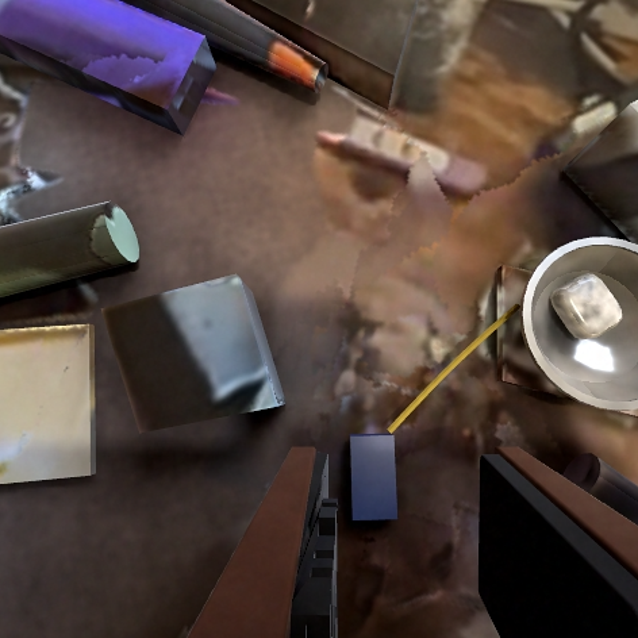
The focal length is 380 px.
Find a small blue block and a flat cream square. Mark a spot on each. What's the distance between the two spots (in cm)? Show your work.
Small blue block: pixel (368, 499), depth ≈ 8.5 cm
Flat cream square: pixel (18, 421), depth ≈ 8.9 cm
Gap in the image plane ≈ 8.3 cm
Depth gap = 8.9 − 8.5 = 0.4 cm
Distance = √(gap in the image plane² + depth gap²) = √(8.3² + 0.4²) = 8.3 cm
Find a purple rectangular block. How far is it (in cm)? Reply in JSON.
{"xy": [156, 77], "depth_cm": 9.5}
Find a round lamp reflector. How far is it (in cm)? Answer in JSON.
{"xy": [607, 306], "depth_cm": 8.5}
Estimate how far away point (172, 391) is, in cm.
7.7
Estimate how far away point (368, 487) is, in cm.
8.5
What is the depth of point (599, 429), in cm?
9.2
